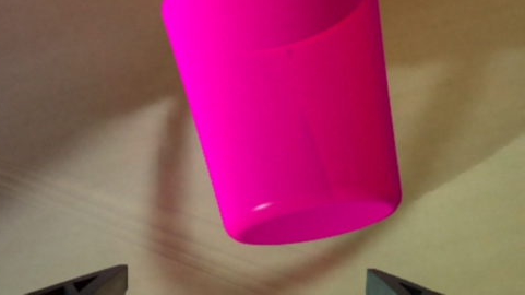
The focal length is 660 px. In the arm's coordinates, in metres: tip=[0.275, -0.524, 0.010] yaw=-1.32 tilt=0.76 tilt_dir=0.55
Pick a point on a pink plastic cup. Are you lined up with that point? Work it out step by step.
Pink plastic cup: at (306, 101)
Going straight down, the gripper lands: below the picture
Error right in the picture ~ 0.004 m
Error up in the picture ~ 0.061 m
Picture right, in the arm's axes = (cos(yaw), sin(yaw)) = (cos(-1.32), sin(-1.32)) = (0.248, -0.969)
Picture up, in the arm's axes = (-sin(yaw), cos(yaw)) = (0.969, 0.248)
Move = error right * picture right + error up * picture up = 0.004 * (0.248, -0.969) + 0.061 * (0.969, 0.248) = (0.060, 0.011) m
New position = tip + move = (0.275, -0.524) + (0.060, 0.011) = (0.335, -0.513) m
Length of the move = sqrt(0.060**2 + 0.011**2) = 0.061 m
Lined up (within 0.02 m)? 0.061 >= 0.02, so no
